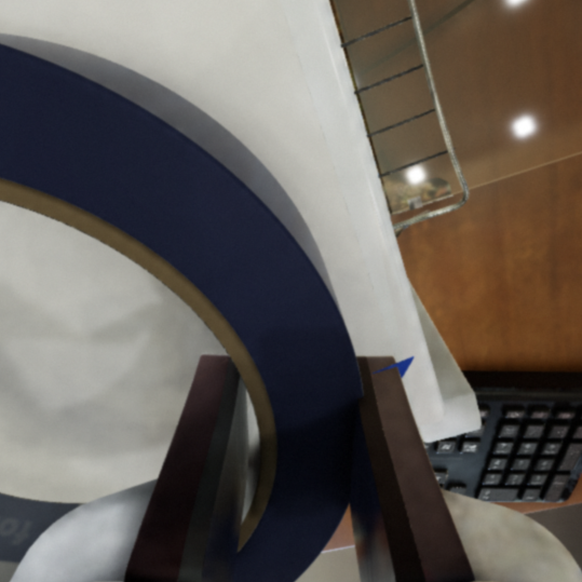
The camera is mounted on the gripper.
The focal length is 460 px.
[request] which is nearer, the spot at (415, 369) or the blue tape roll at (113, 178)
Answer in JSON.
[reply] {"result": "blue tape roll at (113, 178)"}
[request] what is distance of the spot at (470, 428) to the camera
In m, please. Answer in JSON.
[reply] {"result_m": 0.13}
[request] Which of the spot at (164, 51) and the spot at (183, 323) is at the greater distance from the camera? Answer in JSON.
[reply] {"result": "spot at (183, 323)"}
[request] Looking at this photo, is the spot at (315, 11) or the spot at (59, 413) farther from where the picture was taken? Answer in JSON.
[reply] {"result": "spot at (59, 413)"}
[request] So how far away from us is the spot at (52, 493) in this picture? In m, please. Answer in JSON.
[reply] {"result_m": 0.14}
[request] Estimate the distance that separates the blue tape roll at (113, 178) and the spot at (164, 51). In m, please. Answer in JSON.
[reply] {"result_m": 0.05}
